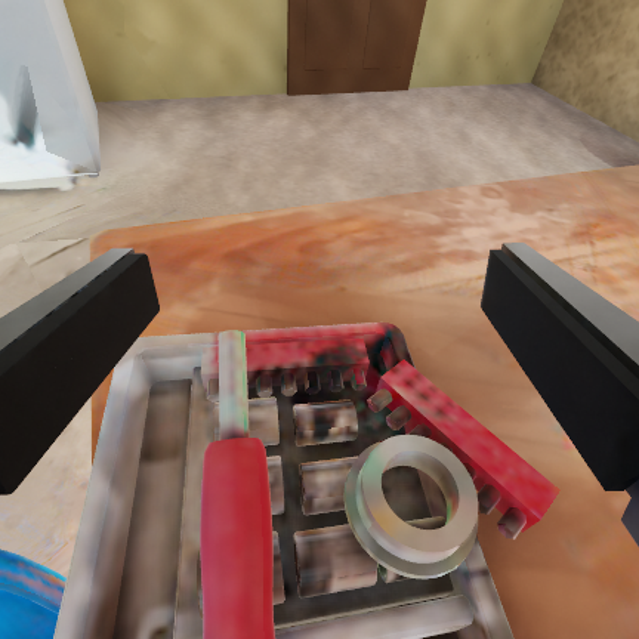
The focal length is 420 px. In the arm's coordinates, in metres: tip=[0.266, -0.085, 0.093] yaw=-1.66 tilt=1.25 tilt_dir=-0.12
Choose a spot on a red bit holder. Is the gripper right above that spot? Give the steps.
Red bit holder: pixel (488, 456)
Where the gripper would land: (300, 472)
Offset right in the image ≈ 0.059 m
Offset up in the image ≈ -0.003 m
Image right, in the arm's axes = (cos(yaw), sin(yaw)) = (cos(-1.66), sin(-1.66)) = (-0.089, -0.996)
Image up, in the arm's axes = (-sin(yaw), cos(yaw)) = (0.996, -0.089)
Move = offset right × image right + offset up × image up = 0.059 × (-0.089, -0.996) + (-0.003) × (0.996, -0.089) = (-0.008, -0.058) m
Goal = tip + move = (0.266, -0.085) + (-0.008, -0.058) = (0.258, -0.143) m
Distance to move = √((-0.008)² + (-0.058)²) = 0.059 m
Lined up (within 0.02 m)? 0.059 ≥ 0.02, so no
